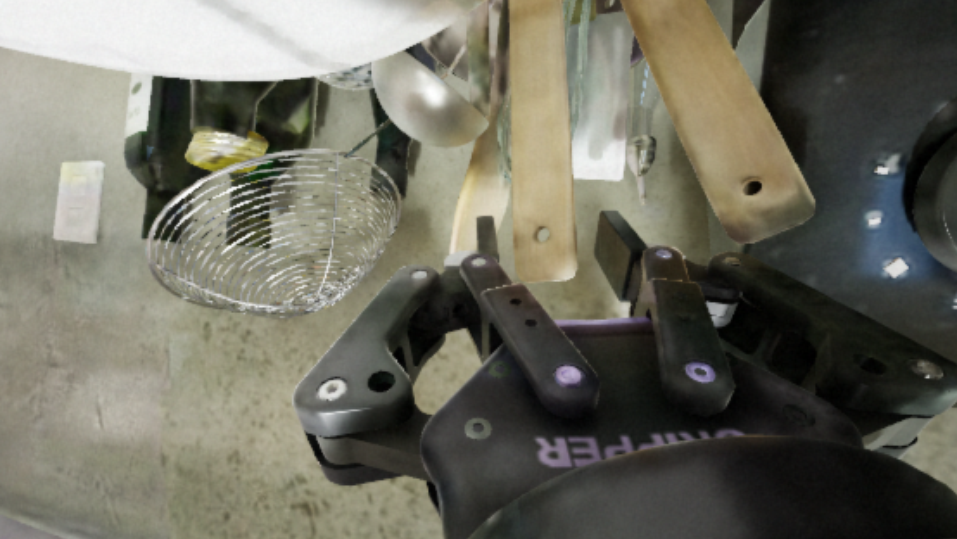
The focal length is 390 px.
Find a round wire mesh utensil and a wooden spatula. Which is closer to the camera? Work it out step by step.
Round wire mesh utensil: pixel (316, 299), depth ≈ 23.0 cm
Wooden spatula: pixel (546, 107), depth ≈ 16.6 cm
Comparison: 16.6 < 23.0
Answer: wooden spatula
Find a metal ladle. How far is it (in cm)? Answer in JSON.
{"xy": [427, 99], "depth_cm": 15.2}
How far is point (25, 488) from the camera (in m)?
0.449
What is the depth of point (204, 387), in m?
0.378
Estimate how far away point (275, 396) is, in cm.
35.3
